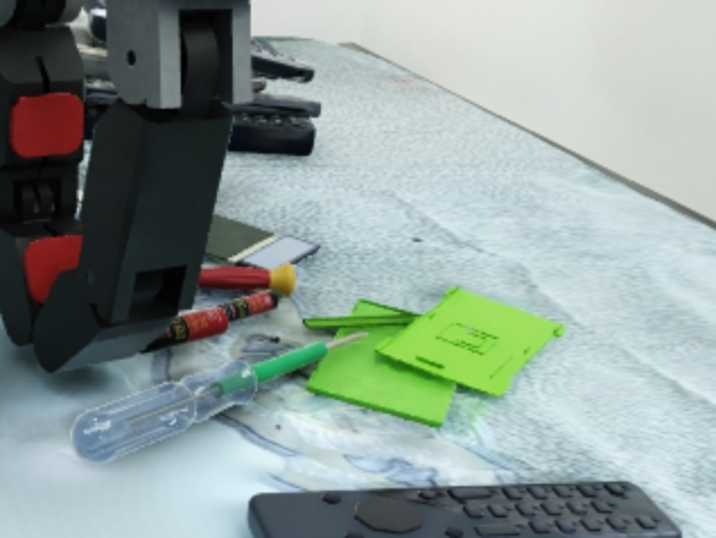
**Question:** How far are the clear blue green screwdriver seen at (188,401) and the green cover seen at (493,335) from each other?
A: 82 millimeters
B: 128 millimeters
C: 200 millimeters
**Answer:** C

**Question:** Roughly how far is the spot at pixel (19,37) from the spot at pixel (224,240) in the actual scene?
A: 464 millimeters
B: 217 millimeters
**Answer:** B

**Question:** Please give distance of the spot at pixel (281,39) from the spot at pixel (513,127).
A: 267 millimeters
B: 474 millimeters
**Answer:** A

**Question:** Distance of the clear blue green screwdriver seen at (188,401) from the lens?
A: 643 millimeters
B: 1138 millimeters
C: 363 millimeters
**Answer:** A

